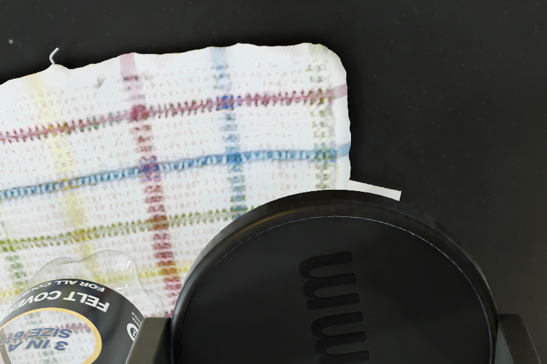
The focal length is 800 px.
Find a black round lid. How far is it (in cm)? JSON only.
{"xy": [394, 346], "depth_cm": 19.0}
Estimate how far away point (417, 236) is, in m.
0.176
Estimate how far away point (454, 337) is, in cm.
18.8
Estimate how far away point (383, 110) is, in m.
0.396
